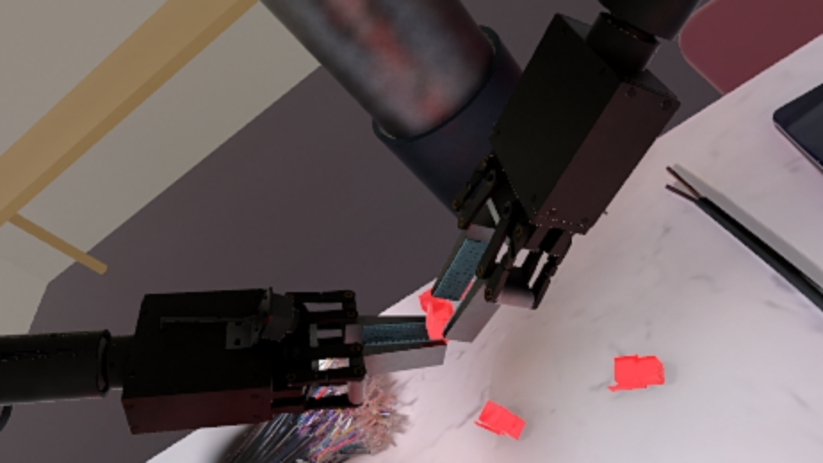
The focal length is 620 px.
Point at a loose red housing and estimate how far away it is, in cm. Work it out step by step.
Location: (627, 376)
Edges: (614, 374), (664, 369)
Apparent span = √((664 − 614)² + (374 − 369)²) = 50 px
Physical span ≈ 3.3 cm
Distance from the camera = focal length × physical span / apparent span = 620 × 3.3 / 50 = 40.9 cm
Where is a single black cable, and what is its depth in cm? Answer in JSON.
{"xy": [818, 294], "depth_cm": 38.3}
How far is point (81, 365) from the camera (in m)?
0.408
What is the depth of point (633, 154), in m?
0.334
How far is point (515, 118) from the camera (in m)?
0.393
